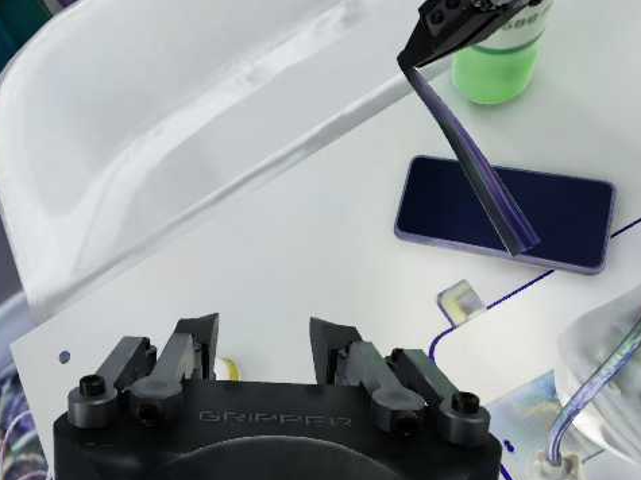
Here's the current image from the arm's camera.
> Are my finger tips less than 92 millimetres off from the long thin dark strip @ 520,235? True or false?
False
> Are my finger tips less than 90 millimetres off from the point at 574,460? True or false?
False
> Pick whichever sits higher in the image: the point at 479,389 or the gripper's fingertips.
The gripper's fingertips
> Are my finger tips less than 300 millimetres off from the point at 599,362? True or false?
True
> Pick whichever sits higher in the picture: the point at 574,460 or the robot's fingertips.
The robot's fingertips
